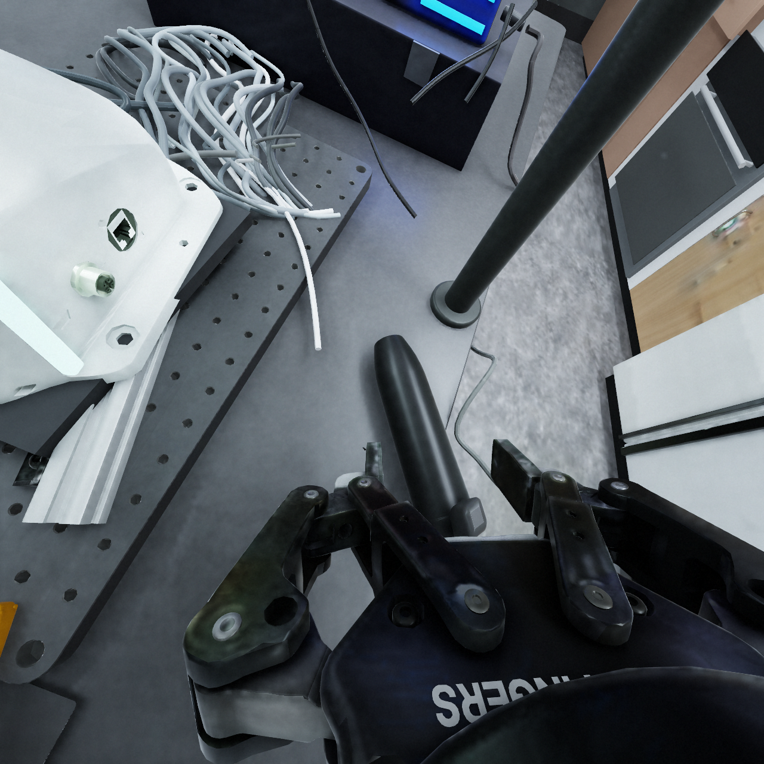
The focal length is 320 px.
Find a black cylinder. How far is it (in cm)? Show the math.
Pixel: (416, 421)
Endpoints: (396, 451), (445, 429)
Size in the image = √((445 − 396)² + (451 − 429)²) = 54 px
Real size ≈ 3.9 cm
Distance from the camera = focal length × real size / size in the image = 320 × 3.9 / 54 = 23.1 cm
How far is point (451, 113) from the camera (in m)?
0.357
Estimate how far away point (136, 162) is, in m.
0.181
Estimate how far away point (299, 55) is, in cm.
35.8
